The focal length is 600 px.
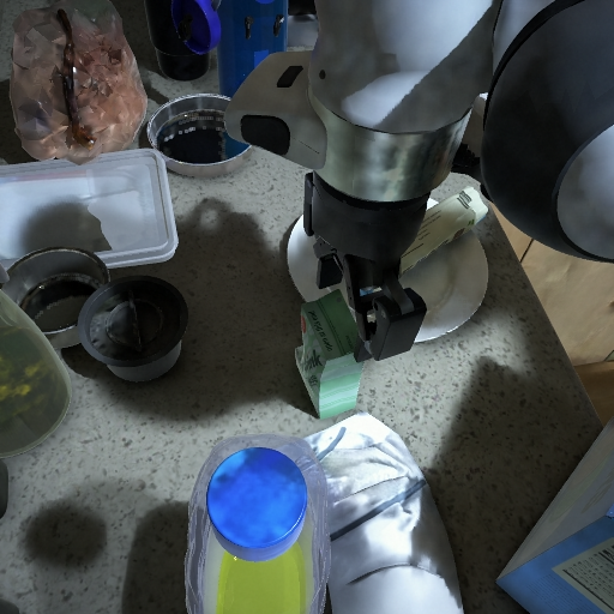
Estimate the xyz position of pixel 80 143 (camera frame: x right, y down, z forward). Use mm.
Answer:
(-265, -192, 701)

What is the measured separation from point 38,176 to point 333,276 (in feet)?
1.390

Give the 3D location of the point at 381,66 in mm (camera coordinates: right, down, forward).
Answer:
(33, -106, 263)

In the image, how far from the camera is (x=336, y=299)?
0.514 meters

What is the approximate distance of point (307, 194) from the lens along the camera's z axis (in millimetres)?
451

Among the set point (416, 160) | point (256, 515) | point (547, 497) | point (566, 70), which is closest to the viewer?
point (566, 70)

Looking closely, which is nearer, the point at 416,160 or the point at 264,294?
the point at 416,160

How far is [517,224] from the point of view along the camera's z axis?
0.231 m

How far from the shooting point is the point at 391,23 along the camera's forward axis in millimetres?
244

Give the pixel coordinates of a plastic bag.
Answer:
[77, 62]

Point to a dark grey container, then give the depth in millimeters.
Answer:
(136, 330), 549 millimeters

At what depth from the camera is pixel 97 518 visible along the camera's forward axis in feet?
1.650

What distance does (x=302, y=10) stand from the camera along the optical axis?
3.214ft

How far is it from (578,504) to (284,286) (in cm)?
35.8

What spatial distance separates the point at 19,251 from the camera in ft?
2.119

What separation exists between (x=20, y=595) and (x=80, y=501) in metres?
0.079

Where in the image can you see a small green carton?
[335, 338]

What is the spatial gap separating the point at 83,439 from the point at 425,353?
341mm

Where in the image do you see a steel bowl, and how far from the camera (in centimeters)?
(184,126), 79.8 centimeters

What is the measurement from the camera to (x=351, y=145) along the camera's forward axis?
30.0cm

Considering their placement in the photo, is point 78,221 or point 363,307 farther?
point 78,221
